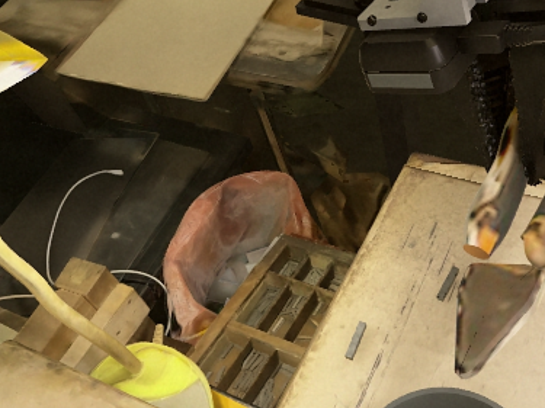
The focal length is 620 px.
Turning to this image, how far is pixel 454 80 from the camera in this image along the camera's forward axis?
0.244m

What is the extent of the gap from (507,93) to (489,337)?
134 millimetres

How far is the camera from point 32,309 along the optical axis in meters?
0.945

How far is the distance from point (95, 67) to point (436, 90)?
825mm

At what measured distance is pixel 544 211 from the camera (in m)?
0.282

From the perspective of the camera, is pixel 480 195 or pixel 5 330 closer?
pixel 480 195

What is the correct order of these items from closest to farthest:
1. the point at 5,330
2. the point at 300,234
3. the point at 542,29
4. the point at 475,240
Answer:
the point at 542,29, the point at 475,240, the point at 5,330, the point at 300,234

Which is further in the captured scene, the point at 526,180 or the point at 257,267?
the point at 257,267

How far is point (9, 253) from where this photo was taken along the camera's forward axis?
45.8cm

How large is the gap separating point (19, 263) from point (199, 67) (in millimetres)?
517

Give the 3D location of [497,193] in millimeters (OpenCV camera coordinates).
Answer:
(112, -5, 301)

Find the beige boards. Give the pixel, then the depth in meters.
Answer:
[214, 23], 0.971 meters

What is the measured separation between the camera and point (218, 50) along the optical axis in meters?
0.927

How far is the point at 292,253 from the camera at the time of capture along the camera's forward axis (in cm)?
87.8

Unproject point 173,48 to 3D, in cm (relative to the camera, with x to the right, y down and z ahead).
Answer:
(-15.0, -23.7, 95.8)

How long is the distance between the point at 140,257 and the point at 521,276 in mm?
746

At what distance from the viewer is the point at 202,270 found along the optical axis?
102.8 centimetres

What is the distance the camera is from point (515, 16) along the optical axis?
286 mm
